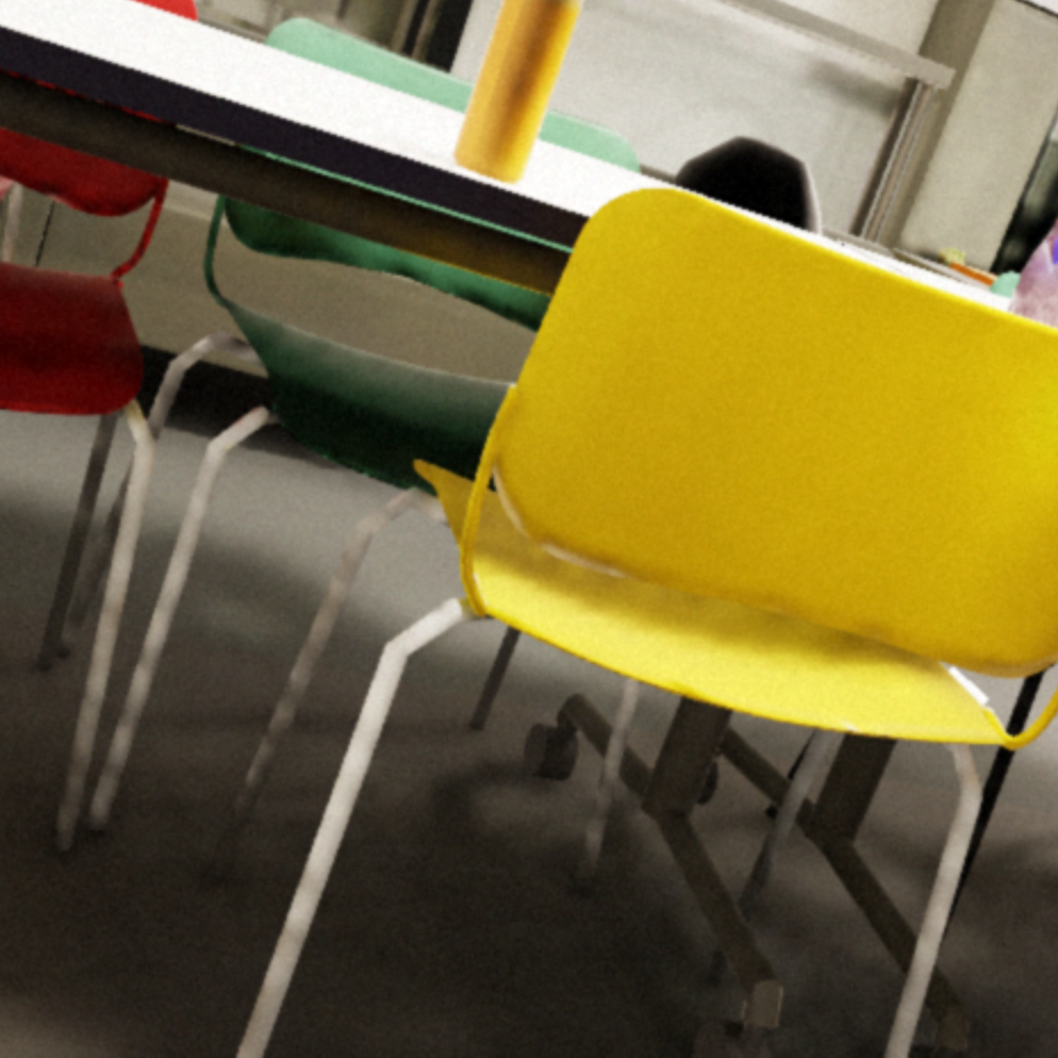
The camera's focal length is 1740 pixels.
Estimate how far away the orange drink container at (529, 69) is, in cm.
117.5
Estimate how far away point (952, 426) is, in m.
1.142
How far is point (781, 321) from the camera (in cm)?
109.9
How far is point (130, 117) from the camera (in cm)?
143.5
